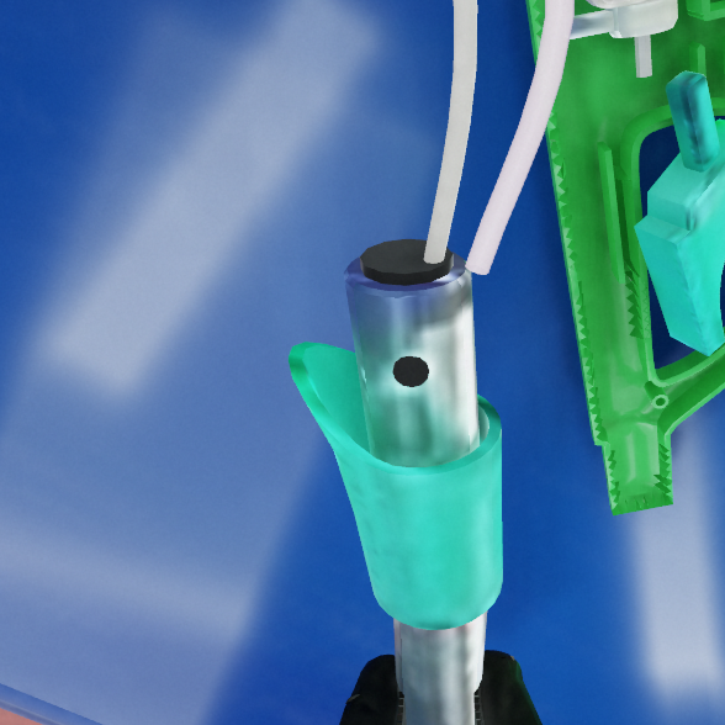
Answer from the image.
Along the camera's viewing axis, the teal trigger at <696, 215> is 4.0 inches out.
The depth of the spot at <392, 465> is 2.7 inches.
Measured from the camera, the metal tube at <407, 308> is 2.3 inches away.
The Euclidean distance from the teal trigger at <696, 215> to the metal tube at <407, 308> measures 2.5 inches.
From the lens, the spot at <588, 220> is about 4.7 inches away.
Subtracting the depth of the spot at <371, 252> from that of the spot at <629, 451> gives 3.0 inches.
